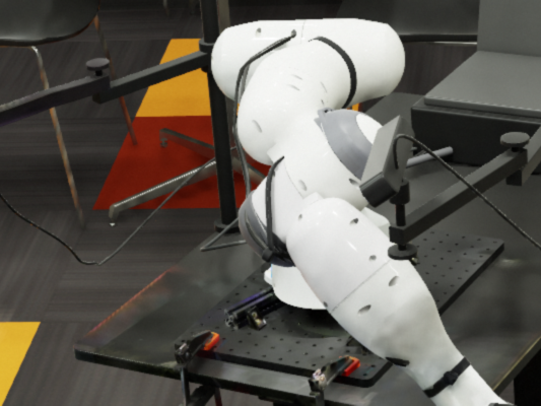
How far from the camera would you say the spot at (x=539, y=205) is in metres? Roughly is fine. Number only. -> 3.5
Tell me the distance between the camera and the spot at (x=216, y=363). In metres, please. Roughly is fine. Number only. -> 3.1
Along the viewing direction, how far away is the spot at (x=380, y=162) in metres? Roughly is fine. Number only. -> 2.4
